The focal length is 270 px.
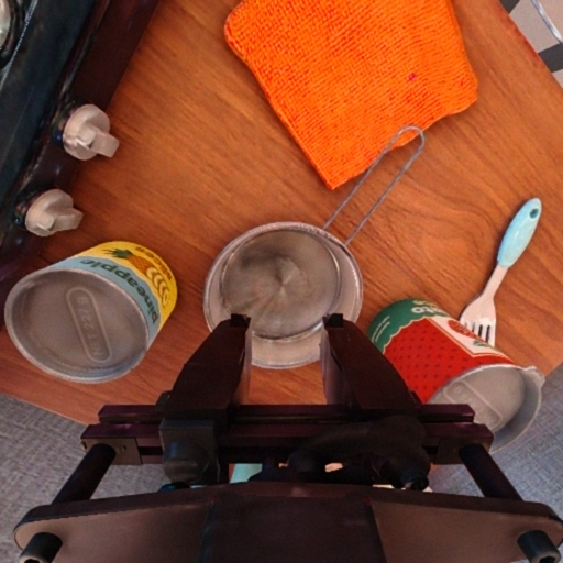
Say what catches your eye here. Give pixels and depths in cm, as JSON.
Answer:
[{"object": "silver metal pan", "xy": [283, 305], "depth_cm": 20.1}]

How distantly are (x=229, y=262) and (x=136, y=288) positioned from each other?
6.1cm

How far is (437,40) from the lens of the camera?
0.474 feet

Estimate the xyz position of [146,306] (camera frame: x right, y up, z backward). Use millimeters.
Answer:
(-70, -13, -143)

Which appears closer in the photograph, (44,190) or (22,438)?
(44,190)

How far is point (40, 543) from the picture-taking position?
0.048 meters

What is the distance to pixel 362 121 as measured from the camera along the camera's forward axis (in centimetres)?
15.6

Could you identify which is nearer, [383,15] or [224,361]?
[224,361]

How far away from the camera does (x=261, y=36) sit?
0.139m

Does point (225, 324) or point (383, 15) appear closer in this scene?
point (225, 324)

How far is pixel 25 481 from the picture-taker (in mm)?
186

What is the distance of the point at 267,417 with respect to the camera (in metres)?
0.072

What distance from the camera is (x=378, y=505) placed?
48 mm

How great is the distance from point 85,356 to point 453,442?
0.171 meters

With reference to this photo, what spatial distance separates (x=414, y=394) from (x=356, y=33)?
0.564ft

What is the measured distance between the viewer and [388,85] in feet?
0.495

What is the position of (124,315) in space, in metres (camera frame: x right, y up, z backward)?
(-0.082, -0.018, -0.143)

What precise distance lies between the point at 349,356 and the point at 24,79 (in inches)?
6.37
